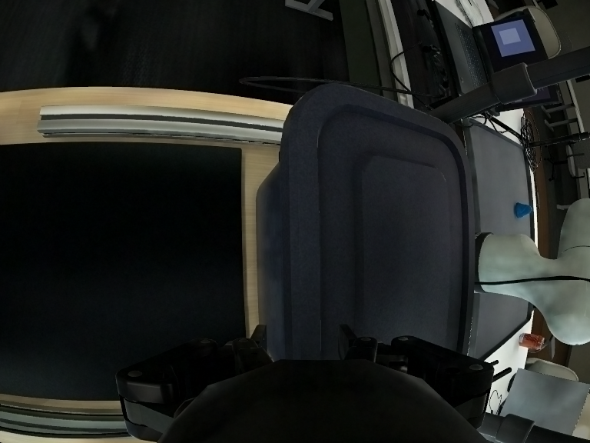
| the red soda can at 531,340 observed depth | 894mm |
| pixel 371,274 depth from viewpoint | 257mm |
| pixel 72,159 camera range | 314mm |
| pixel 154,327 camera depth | 358mm |
